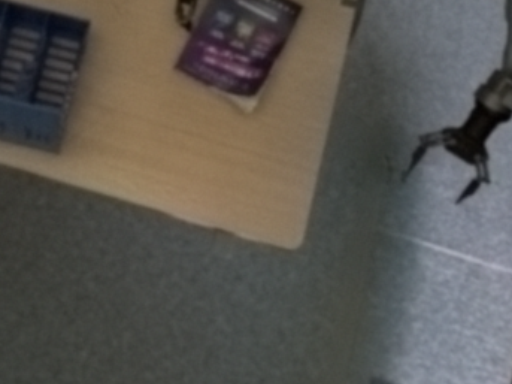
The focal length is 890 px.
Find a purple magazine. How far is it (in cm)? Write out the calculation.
Location: (239, 53)
Edges: (198, 19), (277, 60)
Size in pixels = √((277 − 198)² + (60 − 19)²) = 89 px
Real size ≈ 18.5 cm
Depth = focal length × real size ÷ size in pixels = 890 × 18.5 ÷ 89 = 185.0 cm
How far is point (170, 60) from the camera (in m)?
1.832
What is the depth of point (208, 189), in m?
1.766
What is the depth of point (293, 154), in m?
1.809
